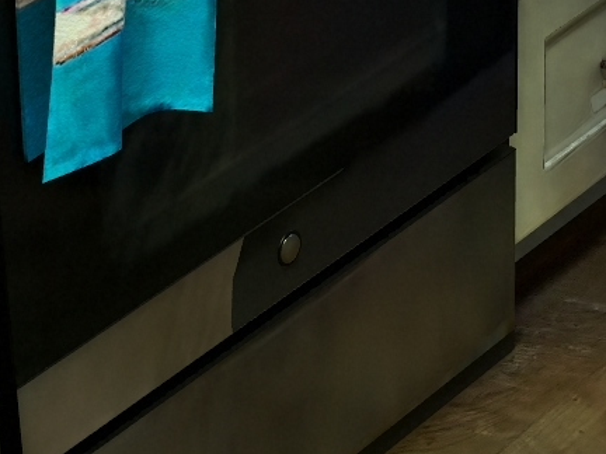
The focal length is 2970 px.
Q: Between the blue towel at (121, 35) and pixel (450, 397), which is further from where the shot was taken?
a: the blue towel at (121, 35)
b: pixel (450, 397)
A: b
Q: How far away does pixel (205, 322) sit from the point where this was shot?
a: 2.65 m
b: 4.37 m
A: a
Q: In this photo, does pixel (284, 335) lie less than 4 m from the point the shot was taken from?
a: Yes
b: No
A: a
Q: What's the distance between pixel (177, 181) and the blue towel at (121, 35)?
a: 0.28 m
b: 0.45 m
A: a
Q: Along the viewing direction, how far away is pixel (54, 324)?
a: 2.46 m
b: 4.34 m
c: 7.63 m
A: a
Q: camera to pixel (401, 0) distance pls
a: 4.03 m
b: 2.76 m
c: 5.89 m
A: b
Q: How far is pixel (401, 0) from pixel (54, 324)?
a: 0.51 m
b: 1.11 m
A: a
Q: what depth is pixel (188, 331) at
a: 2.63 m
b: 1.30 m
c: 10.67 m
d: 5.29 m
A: a
